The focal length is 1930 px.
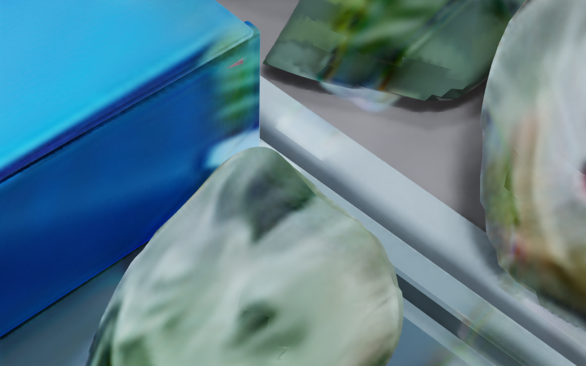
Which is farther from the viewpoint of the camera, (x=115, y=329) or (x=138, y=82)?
(x=138, y=82)

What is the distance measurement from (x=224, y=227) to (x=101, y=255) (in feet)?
0.67

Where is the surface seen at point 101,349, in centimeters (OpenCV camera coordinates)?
(-12.4, 10.7, 124.4)

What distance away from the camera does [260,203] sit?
1.27m

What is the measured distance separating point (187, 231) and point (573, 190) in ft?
0.94

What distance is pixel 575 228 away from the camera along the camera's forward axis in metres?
1.38

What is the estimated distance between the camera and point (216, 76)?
1437mm

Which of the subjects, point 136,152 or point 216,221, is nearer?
point 216,221

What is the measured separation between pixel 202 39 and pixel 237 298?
264 mm

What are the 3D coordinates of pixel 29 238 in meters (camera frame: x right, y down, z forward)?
(-0.185, 0.039, 1.359)

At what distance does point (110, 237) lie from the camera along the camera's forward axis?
1.43 m

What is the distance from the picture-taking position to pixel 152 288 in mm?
1249

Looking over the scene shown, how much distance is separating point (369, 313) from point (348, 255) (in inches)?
1.63

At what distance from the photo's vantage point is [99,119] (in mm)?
1349

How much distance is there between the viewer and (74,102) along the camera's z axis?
135.9 centimetres

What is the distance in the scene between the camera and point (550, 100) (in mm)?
1422

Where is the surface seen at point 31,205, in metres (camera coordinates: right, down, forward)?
(-0.182, 0.015, 1.343)

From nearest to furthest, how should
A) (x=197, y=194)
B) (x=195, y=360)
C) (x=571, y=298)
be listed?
1. (x=195, y=360)
2. (x=197, y=194)
3. (x=571, y=298)

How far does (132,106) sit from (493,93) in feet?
0.94

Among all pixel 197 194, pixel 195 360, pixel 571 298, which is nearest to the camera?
pixel 195 360

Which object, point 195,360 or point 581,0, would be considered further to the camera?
point 581,0

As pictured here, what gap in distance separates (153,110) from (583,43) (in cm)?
32.7

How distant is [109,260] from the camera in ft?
4.75
